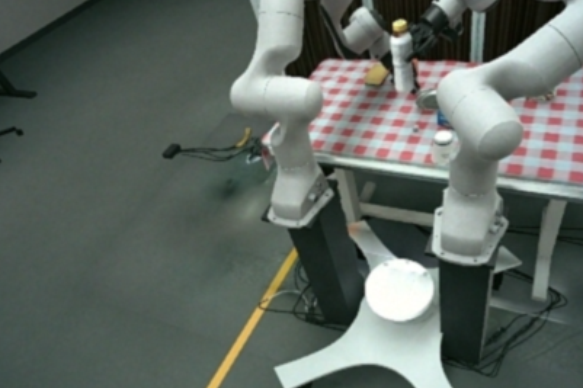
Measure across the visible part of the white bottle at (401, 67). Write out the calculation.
Actual size ≈ 19.1 cm
Opposite edges: (400, 30), (403, 92)
Apparent size = √((403 - 400)² + (92 - 30)²) = 62 px
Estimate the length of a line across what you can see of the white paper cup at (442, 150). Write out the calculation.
Actual size ≈ 10.7 cm
Opposite edges: (441, 165), (444, 129)
Apparent size = √((444 - 441)² + (165 - 129)²) = 36 px
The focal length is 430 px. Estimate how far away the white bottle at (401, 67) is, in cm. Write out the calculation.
Distance from the camera = focal length × actual size / apparent size = 430 × 19.1 / 62 = 132.5 cm
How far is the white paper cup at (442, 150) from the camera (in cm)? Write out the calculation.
Distance from the camera = focal length × actual size / apparent size = 430 × 10.7 / 36 = 127.8 cm
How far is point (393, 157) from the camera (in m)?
1.380
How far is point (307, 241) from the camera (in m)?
1.431
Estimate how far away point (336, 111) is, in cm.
162.3
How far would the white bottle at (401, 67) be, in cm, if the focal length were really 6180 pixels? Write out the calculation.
Distance from the camera = focal length × actual size / apparent size = 6180 × 19.1 / 62 = 1903.8 cm
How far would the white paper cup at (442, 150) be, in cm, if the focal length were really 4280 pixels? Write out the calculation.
Distance from the camera = focal length × actual size / apparent size = 4280 × 10.7 / 36 = 1272.1 cm
